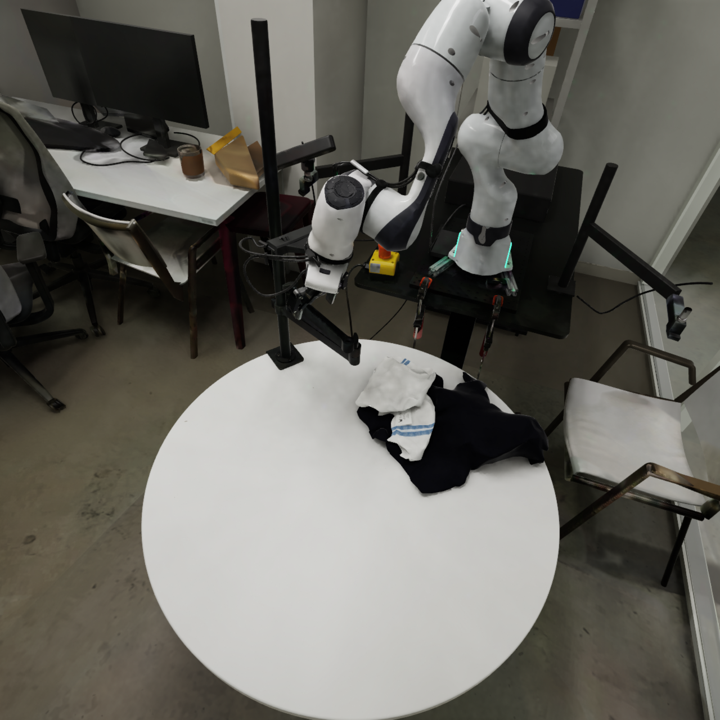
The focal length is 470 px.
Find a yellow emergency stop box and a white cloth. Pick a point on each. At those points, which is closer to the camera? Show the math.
Yellow emergency stop box: pixel (390, 274), depth ≈ 132.7 cm
White cloth: pixel (402, 392), depth ≈ 113.5 cm
Depths: 113.5 < 132.7
Closer: white cloth
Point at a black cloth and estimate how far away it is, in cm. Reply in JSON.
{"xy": [474, 445], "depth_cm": 104.4}
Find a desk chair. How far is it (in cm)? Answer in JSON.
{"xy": [17, 303], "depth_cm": 181.5}
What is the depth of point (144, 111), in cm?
209.5
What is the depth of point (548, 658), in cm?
144.0
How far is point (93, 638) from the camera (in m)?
1.418
